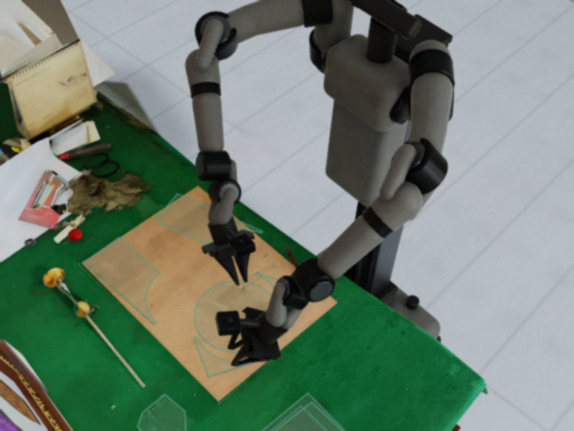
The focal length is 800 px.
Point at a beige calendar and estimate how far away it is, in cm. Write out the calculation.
Location: (64, 96)
Endpoints: (13, 110), (88, 71)
Apparent size = √((88 - 13)² + (110 - 71)²) = 85 px
Physical size ≈ 21.6 cm
Depth = focal length · physical size / apparent size = 800 · 21.6 / 85 = 203.3 cm
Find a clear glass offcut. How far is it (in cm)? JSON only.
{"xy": [122, 262], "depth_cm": 177.9}
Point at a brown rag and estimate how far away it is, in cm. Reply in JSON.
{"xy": [99, 193], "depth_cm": 188.4}
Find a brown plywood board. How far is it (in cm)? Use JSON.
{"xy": [178, 297], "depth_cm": 172.8}
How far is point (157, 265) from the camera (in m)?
1.781
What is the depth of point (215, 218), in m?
1.648
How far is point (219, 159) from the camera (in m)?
1.633
